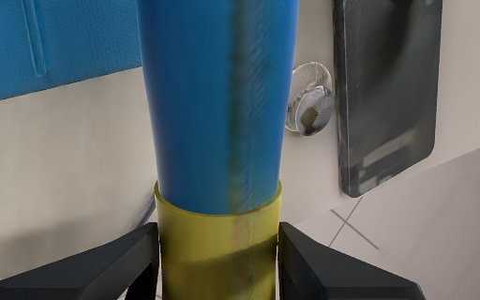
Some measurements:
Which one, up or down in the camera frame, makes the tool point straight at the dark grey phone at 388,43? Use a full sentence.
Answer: For the fingers to point right at the dark grey phone at 388,43, the wrist-cam view says move up.
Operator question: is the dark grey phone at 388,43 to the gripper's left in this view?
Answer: no
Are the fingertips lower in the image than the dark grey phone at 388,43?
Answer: Yes.
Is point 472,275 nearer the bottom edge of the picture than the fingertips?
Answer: Yes.
